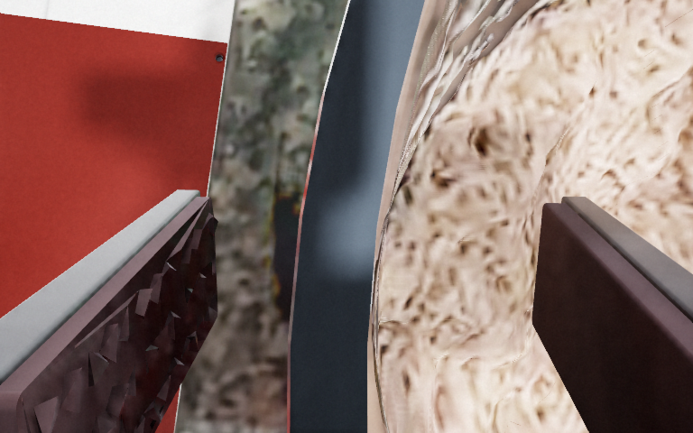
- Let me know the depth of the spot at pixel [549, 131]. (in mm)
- 148 millimeters.
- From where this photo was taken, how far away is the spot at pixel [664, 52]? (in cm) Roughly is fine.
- 16 centimeters.
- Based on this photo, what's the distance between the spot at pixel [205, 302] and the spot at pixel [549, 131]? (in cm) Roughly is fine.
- 9 centimeters.
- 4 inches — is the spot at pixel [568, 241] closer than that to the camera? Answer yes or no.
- Yes.
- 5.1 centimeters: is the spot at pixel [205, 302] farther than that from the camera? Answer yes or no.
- Yes.
